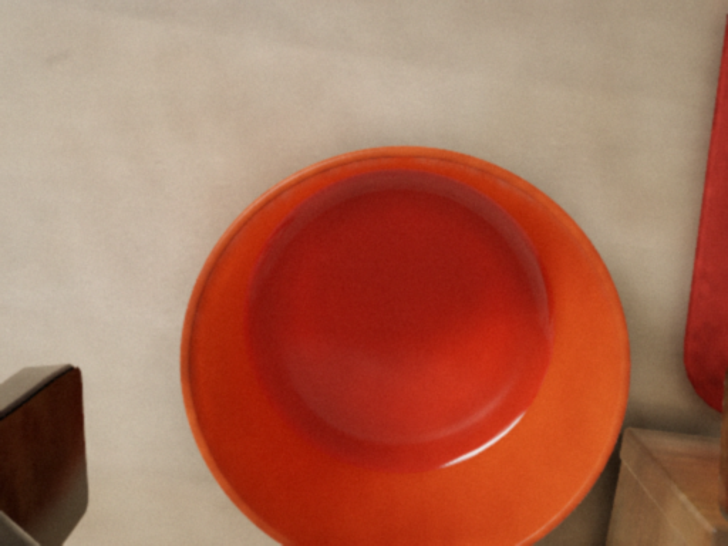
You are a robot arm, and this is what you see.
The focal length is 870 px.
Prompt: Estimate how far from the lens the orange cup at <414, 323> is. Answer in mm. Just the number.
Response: 181

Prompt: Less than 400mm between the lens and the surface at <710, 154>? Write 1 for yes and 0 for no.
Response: 1

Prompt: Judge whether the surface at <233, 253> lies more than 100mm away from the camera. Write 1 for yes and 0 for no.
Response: 1

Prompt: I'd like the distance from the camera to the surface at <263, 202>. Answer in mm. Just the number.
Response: 137

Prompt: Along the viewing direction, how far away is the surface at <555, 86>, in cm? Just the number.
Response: 18.5

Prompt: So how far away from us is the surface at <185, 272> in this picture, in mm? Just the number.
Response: 191

